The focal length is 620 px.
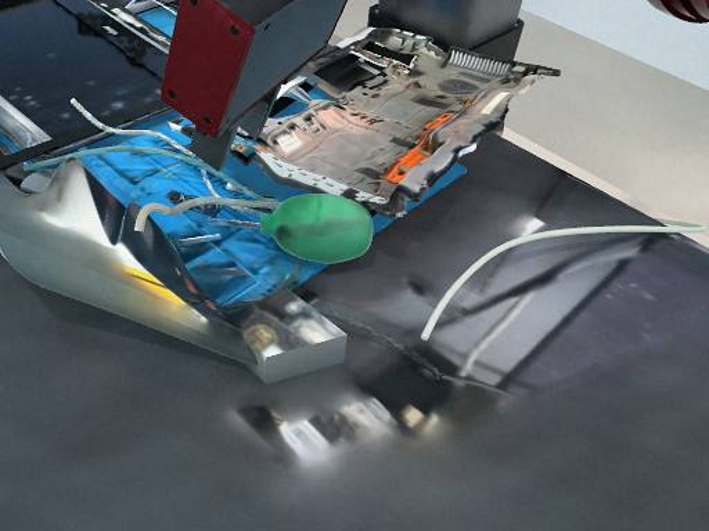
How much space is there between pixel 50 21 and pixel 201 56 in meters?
0.505

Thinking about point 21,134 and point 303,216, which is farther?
point 21,134

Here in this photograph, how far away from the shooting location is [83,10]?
75.7cm

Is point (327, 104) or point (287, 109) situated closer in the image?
point (327, 104)

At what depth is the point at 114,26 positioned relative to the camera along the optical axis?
2.413 feet

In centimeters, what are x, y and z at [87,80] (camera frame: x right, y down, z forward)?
(-28.2, -19.6, 65.5)

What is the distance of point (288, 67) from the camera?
428mm

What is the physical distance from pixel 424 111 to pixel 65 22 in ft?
1.458

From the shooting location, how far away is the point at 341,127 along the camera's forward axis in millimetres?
630

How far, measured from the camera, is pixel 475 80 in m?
0.733

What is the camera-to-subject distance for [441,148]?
55.1 cm

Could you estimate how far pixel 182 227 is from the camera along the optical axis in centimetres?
52.4

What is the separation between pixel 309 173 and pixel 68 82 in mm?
295

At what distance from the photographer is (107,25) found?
73.6 cm

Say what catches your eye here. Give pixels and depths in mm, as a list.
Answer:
- green bulb (338, 230): 485 mm
- black screen bezel (129, 39): 718 mm
- dark grey cable (351, 322): 469 mm
- laptop bottom case (337, 152): 590 mm

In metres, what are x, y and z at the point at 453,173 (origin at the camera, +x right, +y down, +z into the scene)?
(0.100, -0.093, 0.628)

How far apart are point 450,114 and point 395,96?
73mm

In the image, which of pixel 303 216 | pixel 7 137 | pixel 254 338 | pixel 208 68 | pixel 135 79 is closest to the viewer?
pixel 208 68
